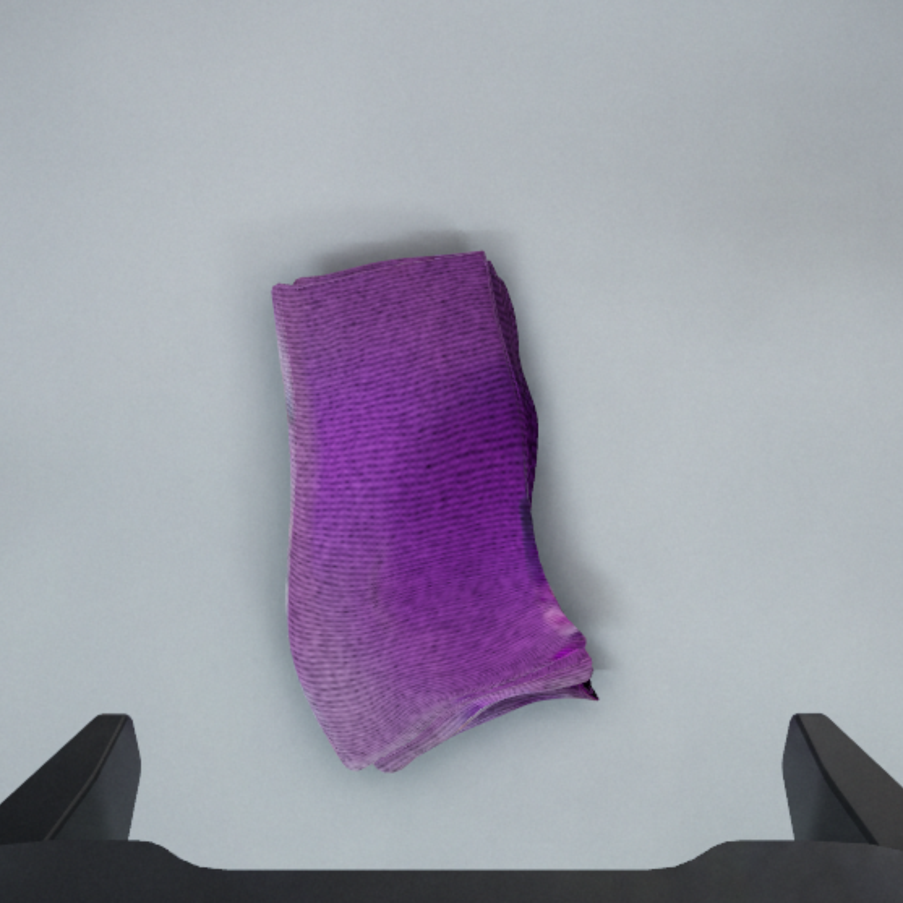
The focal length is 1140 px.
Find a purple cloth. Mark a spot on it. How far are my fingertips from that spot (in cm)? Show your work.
Where the fingertips would meet: pixel (461, 742), depth ≈ 15.2 cm
Purple cloth: pixel (440, 624), depth ≈ 33.7 cm
Ahead = object depth - fingertip depth = 33.7 - 15.2 = 18.5 cm
Right of the fingertips ≈ -0.8 cm
Down from the fingertips ≈ 0.6 cm
Total distance = √(ahead² + right² + down²) = √(18.5² + (-0.8)² + 0.6²) = 18.5 cm
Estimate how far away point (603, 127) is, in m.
0.374
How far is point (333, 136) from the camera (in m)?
0.371
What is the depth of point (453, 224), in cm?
37.0
